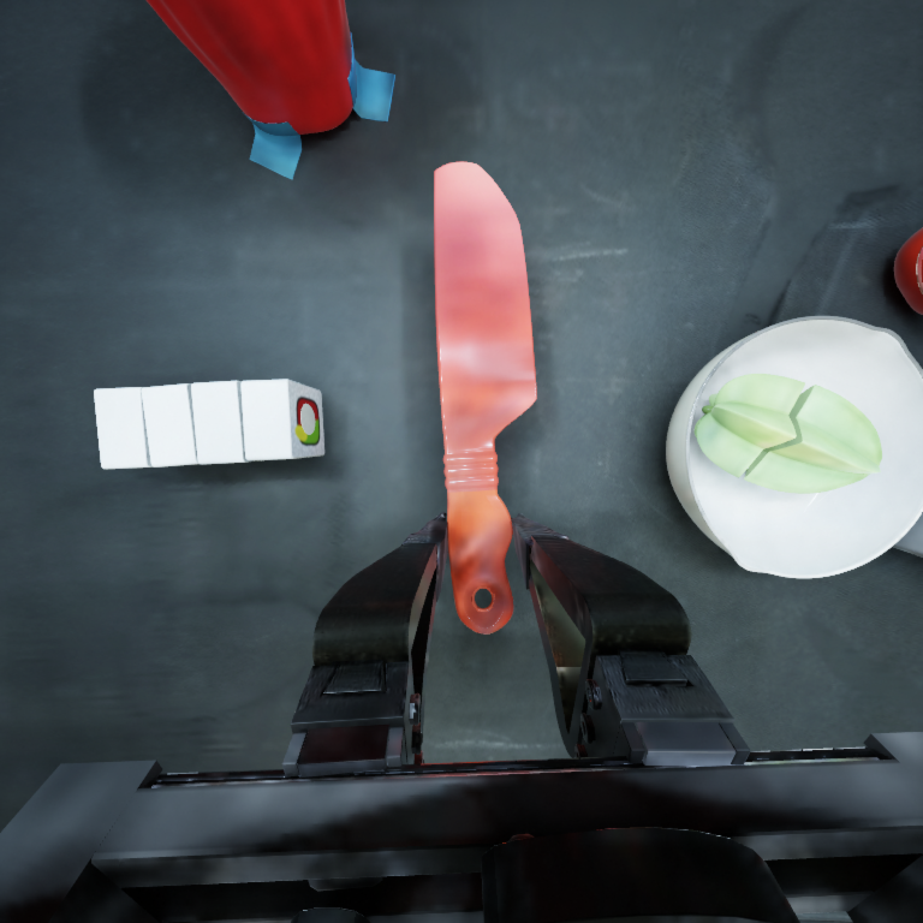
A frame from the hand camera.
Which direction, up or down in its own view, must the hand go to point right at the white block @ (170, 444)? Up
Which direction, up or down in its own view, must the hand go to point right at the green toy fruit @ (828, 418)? Up
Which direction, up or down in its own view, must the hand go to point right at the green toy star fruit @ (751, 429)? Up
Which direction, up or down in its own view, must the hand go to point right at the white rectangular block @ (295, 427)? Up
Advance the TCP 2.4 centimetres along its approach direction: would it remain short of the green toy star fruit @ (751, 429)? No
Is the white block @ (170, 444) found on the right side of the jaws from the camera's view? No
